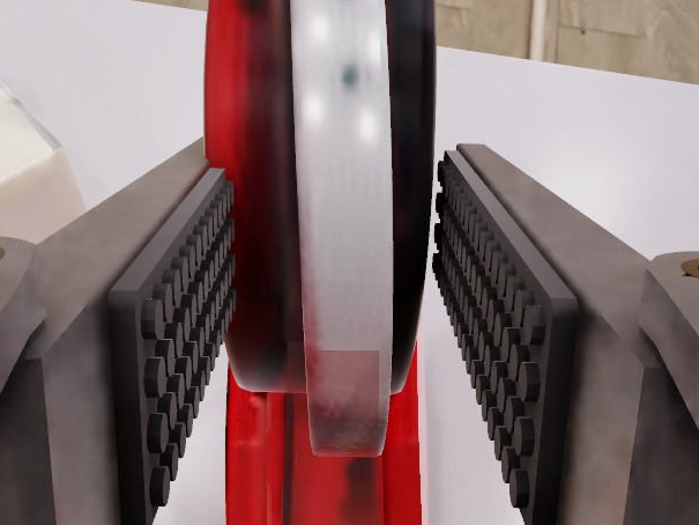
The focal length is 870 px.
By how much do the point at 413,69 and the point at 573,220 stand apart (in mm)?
37

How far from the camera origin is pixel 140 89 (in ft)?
1.421

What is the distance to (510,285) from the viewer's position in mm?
75

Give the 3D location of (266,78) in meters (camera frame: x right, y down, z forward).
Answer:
(-0.011, -0.024, 0.113)

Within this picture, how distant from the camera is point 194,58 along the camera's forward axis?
1.459 feet

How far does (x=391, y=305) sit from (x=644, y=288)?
0.195 ft

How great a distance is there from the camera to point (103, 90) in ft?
1.417

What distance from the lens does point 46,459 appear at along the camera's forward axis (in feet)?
0.167

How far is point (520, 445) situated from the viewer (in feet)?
0.226

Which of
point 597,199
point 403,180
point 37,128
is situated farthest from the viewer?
point 597,199

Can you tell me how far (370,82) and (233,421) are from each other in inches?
6.87

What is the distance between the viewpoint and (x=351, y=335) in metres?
0.113

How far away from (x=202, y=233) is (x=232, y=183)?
0.025m

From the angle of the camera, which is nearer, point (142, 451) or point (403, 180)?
point (142, 451)

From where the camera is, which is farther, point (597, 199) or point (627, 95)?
point (627, 95)

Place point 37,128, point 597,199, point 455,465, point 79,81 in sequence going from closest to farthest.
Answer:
point 37,128, point 455,465, point 597,199, point 79,81

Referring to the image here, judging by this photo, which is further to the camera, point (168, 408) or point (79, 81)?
point (79, 81)

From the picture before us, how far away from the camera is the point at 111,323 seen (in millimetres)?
64

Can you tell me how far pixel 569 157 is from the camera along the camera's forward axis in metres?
0.420

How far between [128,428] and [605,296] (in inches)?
1.44

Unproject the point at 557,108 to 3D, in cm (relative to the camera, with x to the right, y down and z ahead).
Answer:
(10.4, -7.7, 43.5)

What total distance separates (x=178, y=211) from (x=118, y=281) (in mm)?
24

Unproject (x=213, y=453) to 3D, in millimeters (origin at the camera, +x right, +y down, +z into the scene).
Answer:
(-53, 74, 340)
